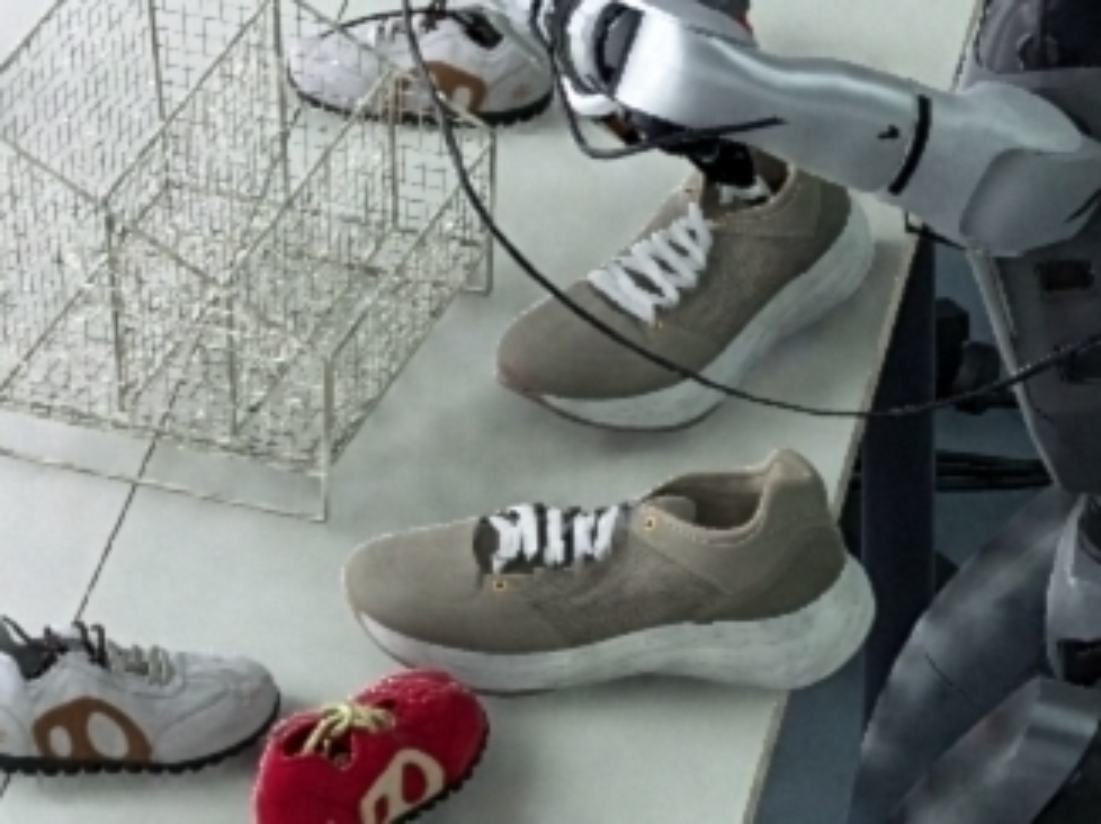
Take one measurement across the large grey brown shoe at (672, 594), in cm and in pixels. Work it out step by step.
True size: about 25.7 cm
Edges: (391, 655), (850, 556)
Apparent size = sqrt((850 - 391)^2 + (655 - 556)^2) = 470 px
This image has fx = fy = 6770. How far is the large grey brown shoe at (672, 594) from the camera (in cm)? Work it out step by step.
Depth = focal length * true size / apparent size = 6770 * 25.7 / 470 = 370.2 cm
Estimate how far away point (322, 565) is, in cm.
383.6
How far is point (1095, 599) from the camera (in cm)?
386.0
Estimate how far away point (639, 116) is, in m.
3.581
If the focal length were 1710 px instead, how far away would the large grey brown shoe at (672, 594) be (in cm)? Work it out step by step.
Depth = focal length * true size / apparent size = 1710 * 25.7 / 470 = 93.5 cm
